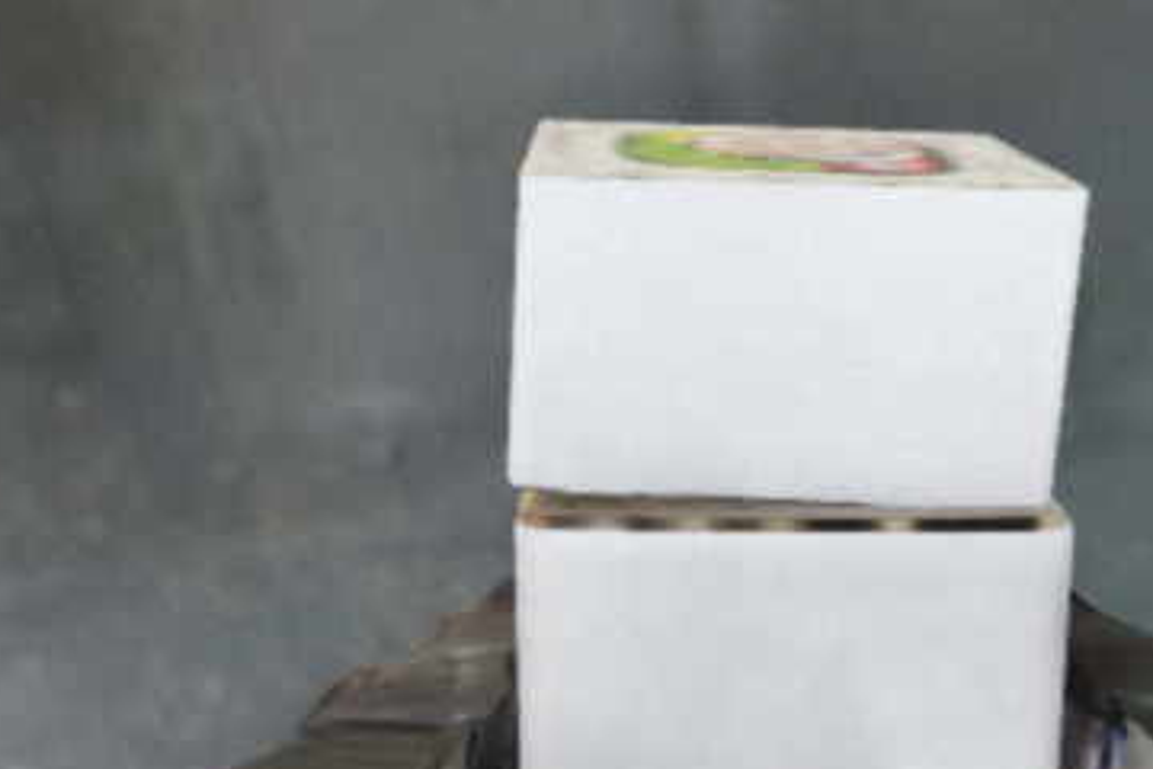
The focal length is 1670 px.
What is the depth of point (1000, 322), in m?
0.11
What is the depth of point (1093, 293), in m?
0.19
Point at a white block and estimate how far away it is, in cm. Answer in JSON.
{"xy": [619, 668], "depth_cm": 11.2}
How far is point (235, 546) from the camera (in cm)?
20.1
